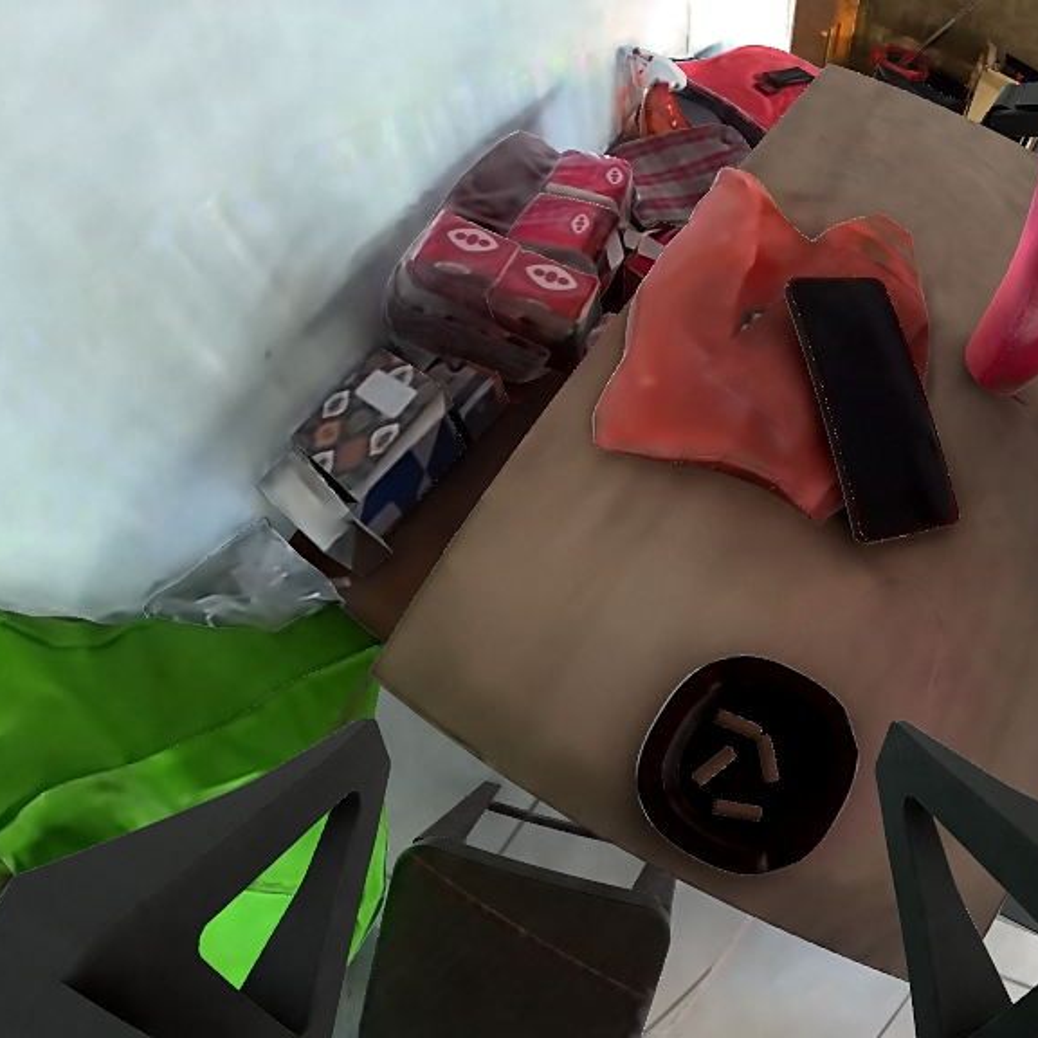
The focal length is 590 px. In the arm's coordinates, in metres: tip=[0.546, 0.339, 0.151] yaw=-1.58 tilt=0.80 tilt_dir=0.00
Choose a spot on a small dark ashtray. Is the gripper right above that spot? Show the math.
Small dark ashtray: at (671, 757)
Where the gripper would land: (637, 745)
Gap right in the picture ≈ 0.016 m
Gap up in the picture ≈ -0.006 m
Picture right, in the arm's axes = (cos(yaw), sin(yaw)) = (cos(-1.58), sin(-1.58)) = (-0.009, -1.000)
Picture up, in the arm's axes = (-sin(yaw), cos(yaw)) = (1.000, -0.009)
Move = gap right × picture right + gap up × picture up = 0.016 × (-0.009, -1.000) + (-0.006) × (1.000, -0.009) = (-0.006, -0.016) m
New position = tip + move = (0.546, 0.339) + (-0.006, -0.016) = (0.540, 0.323) m
Distance to move = √((-0.006)² + (-0.016)²) = 0.017 m
Lined up (within 0.02 m)? 0.017 < 0.02, so yes
